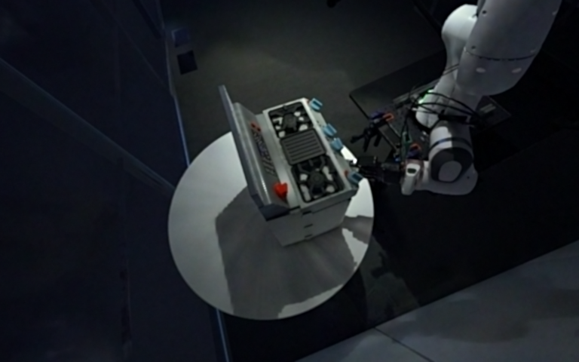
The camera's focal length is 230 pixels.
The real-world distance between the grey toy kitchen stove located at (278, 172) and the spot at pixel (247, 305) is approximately 54cm.
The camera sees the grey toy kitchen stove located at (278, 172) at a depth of 67cm.
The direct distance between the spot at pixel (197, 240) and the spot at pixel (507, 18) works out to 109cm.
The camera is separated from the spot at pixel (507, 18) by 37cm.
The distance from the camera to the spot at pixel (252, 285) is 89cm.
